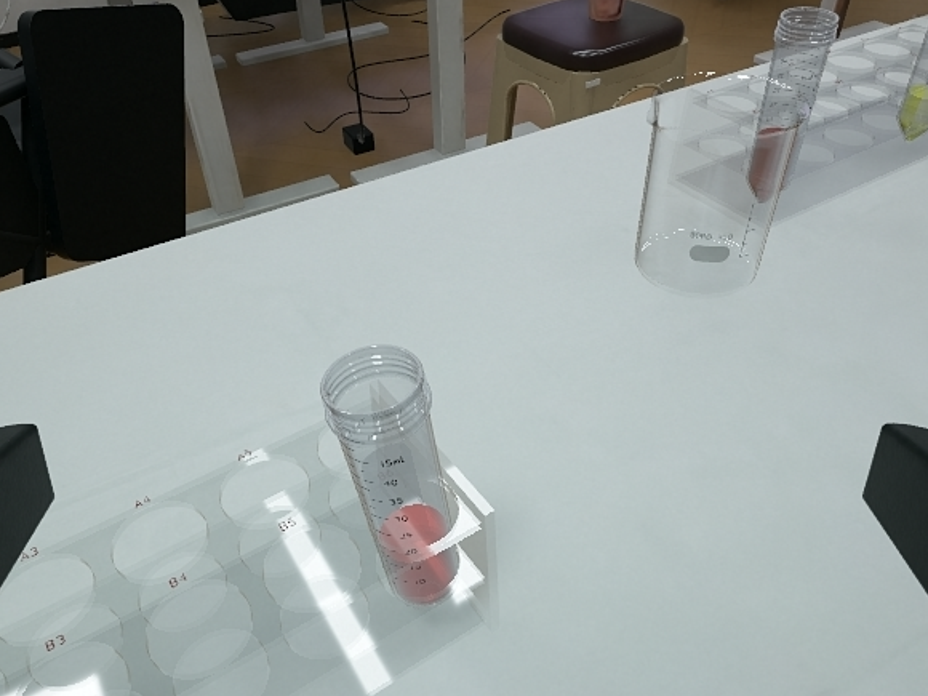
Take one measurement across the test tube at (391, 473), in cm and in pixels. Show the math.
Physical size ≈ 6.8 cm
Edge pixels: (366, 345), (407, 548)
Size in pixels = √((407 - 366)² + (548 - 345)²) = 207 px
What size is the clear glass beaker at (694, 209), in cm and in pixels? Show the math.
Physical size ≈ 12.2 cm
Edge pixels: (668, 290), (741, 72)
Size in pixels = √((741 - 668)² + (290 - 72)²) = 230 px
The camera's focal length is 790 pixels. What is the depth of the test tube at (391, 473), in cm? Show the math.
Distance = focal length × physical size / size in pixels = 790 × 6.8 / 207 = 26.0 cm
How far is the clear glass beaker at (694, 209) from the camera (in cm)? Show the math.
Distance = focal length × physical size / size in pixels = 790 × 12.2 / 230 = 41.9 cm
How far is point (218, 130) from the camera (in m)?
1.69
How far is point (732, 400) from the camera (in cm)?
37.9
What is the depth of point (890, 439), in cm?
8.7
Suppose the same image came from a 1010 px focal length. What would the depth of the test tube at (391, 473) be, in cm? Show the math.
Distance = focal length × physical size / size in pixels = 1010 × 6.8 / 207 = 33.2 cm
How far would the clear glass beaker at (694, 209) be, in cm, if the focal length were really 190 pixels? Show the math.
Distance = focal length × physical size / size in pixels = 190 × 12.2 / 230 = 10.1 cm
